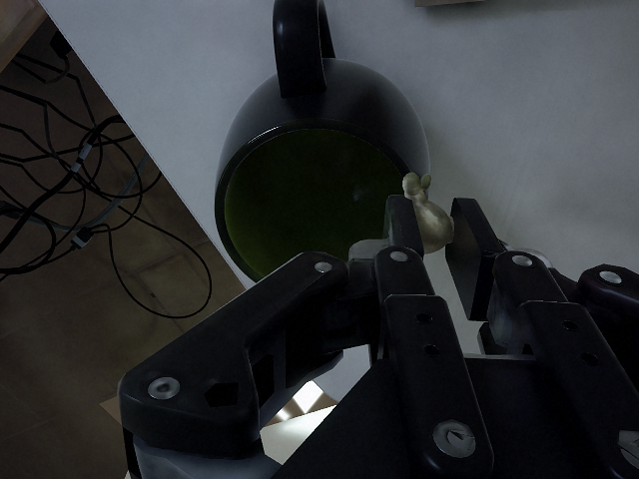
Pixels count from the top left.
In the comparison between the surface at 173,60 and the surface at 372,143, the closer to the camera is the surface at 372,143.
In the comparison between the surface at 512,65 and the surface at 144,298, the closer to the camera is the surface at 512,65.
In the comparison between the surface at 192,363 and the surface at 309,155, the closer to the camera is the surface at 192,363.
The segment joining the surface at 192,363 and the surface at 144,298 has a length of 133.9 cm.
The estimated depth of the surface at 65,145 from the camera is 114.9 cm.
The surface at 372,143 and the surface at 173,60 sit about 15.8 cm from each other.
